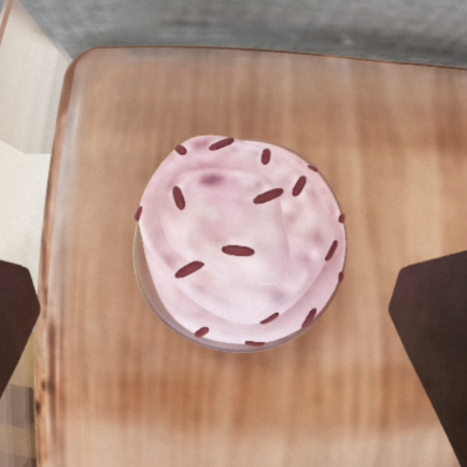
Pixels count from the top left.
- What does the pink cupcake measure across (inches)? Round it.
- about 2in
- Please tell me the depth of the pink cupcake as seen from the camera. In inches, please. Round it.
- about 3in
